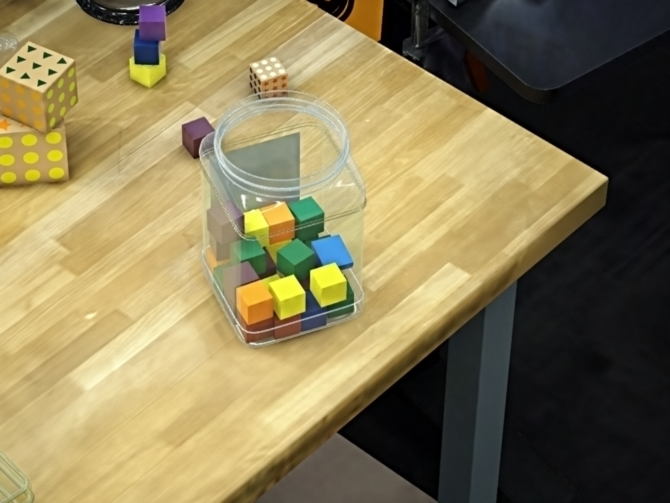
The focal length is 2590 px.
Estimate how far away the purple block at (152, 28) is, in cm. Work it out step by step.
Physical size: about 3.6 cm
Edge pixels: (152, 5), (152, 41)
Apparent size = 41 - 5 = 36 px
Distance = focal length * physical size / apparent size = 2590 * 3.6 / 36 = 259.0 cm
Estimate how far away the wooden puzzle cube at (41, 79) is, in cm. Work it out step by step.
Physical size: about 7.5 cm
Edge pixels: (22, 124), (53, 51)
Apparent size = sqrt((53 - 22)^2 + (124 - 51)^2) = 79 px
Distance = focal length * physical size / apparent size = 2590 * 7.5 / 79 = 245.9 cm
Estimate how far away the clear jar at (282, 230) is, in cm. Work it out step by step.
Physical size: about 22.5 cm
Edge pixels: (280, 90), (285, 339)
Apparent size = sqrt((285 - 280)^2 + (339 - 90)^2) = 249 px
Distance = focal length * physical size / apparent size = 2590 * 22.5 / 249 = 234.0 cm
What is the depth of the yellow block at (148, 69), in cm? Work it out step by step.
Physical size: about 3.5 cm
Edge pixels: (130, 71), (165, 69)
Apparent size = sqrt((165 - 130)^2 + (71 - 69)^2) = 35 px
Distance = focal length * physical size / apparent size = 2590 * 3.5 / 35 = 259.0 cm
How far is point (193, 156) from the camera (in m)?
2.52
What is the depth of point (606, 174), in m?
3.59
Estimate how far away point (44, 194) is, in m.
2.48
